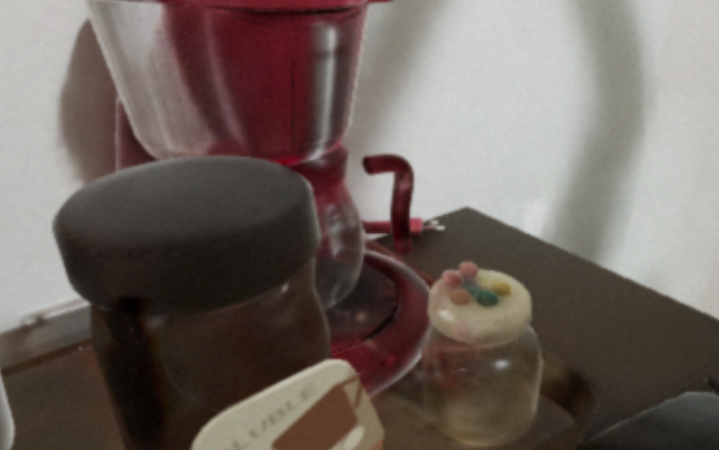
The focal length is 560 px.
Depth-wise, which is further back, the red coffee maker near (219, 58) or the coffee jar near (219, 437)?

the red coffee maker

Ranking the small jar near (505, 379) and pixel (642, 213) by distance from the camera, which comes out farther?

pixel (642, 213)

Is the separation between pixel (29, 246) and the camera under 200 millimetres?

no

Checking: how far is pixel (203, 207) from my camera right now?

194 millimetres

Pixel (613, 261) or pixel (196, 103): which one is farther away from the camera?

pixel (613, 261)

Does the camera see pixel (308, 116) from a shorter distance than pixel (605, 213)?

yes

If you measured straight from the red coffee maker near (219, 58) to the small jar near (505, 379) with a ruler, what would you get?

228 millimetres

